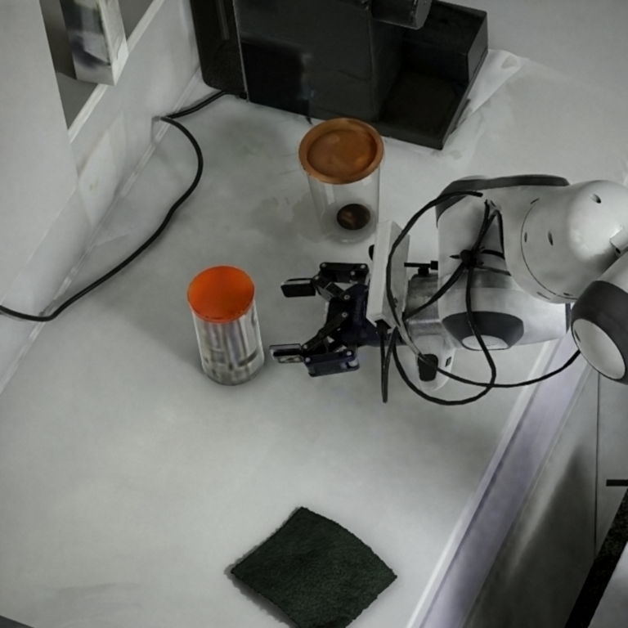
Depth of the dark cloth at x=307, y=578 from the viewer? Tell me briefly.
Depth: 2.74m.
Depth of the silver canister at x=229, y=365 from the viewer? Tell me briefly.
Roughly 2.91m.
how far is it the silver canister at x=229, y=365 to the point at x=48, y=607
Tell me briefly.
roughly 0.35m
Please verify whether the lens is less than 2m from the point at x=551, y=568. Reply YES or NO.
NO.
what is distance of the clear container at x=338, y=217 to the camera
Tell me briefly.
Approximately 3.00m.
